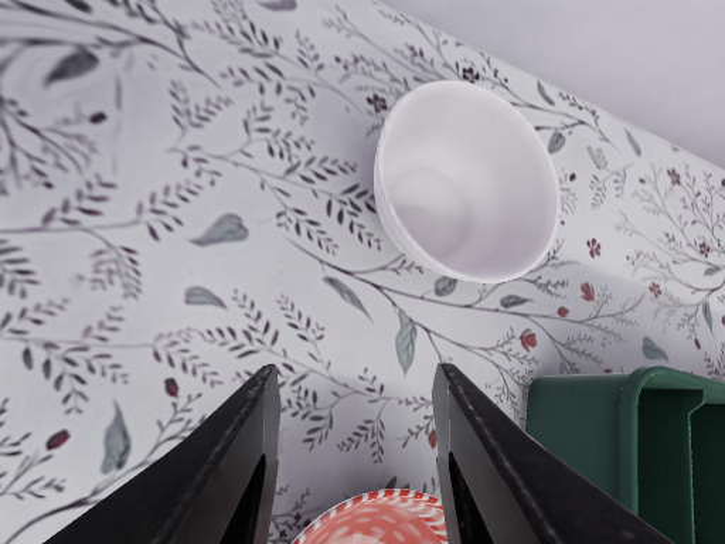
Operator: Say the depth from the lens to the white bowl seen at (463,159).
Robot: 26.5 centimeters.
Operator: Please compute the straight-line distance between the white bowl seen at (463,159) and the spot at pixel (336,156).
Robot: 8.8 centimeters.
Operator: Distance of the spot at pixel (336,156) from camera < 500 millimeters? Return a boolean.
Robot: True
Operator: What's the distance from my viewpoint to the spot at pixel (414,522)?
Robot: 20.1 centimeters.
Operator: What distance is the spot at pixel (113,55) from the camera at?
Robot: 22.1 centimeters.
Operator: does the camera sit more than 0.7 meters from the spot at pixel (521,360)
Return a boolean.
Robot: False
